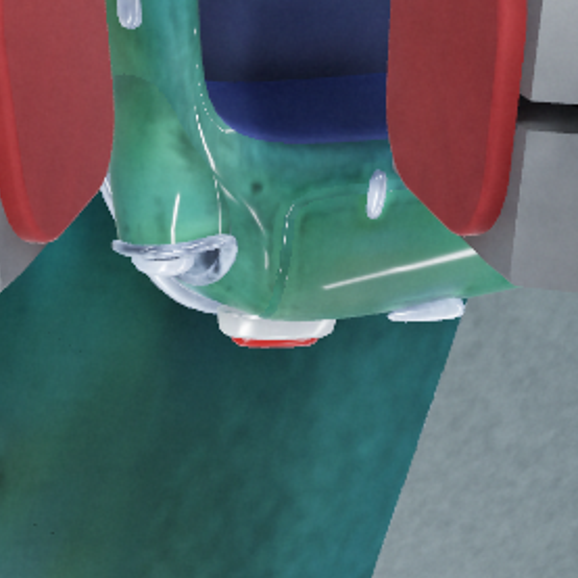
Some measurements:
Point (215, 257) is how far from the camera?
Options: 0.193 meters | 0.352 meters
0.193 meters
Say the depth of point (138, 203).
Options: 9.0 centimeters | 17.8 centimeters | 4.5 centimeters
17.8 centimeters
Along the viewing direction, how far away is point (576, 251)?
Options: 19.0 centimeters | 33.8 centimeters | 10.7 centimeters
10.7 centimeters
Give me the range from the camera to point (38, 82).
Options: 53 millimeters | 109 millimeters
109 millimeters
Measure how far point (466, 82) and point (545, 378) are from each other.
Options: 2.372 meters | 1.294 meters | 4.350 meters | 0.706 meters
1.294 meters
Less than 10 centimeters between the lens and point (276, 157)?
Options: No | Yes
No
